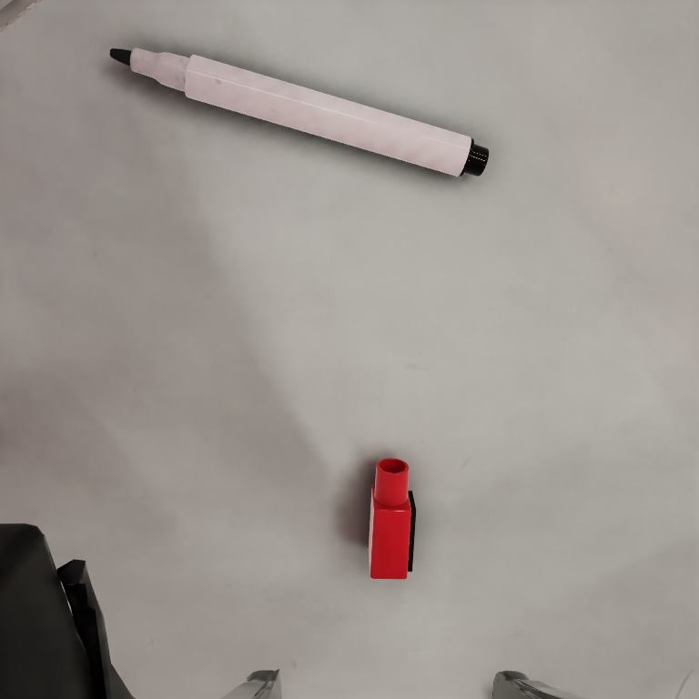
Prompt: left or right of the jaws: the point at x=674, y=329
Response: Right

Prompt: What up/down adjustment of the end effector, in its own frame, centers it on the white pen at x=353, y=124 in cm? No need to be exact.
Response: 11 centimeters up

Prompt: Would the gripper have to move left or right to meet the point at x=463, y=335?
Response: Right

Prompt: Does aligning the hand with the point at x=523, y=296 involve moving right? (yes/no)
Response: Yes

Prompt: How far must you still advance to be level with the point at x=463, y=335 in cm? No need to be exact.
Response: 5 centimeters

